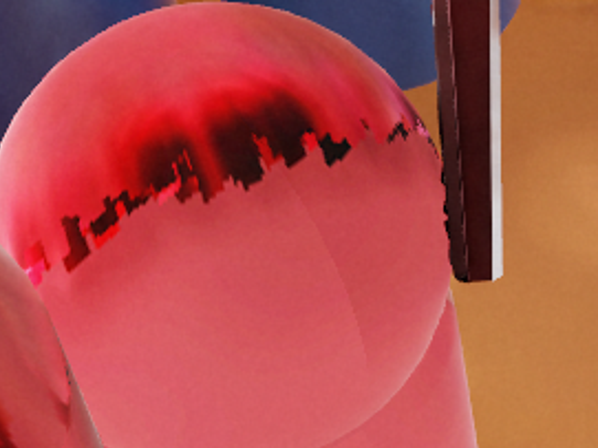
Along the camera's viewing axis, point (157, 325) is 15.5 inches out.
The photo places point (374, 162) at a depth of 15.8 inches.
Point (113, 133) sits 15.7 inches from the camera.
In camera coordinates, point (345, 224) has a depth of 15.6 inches.
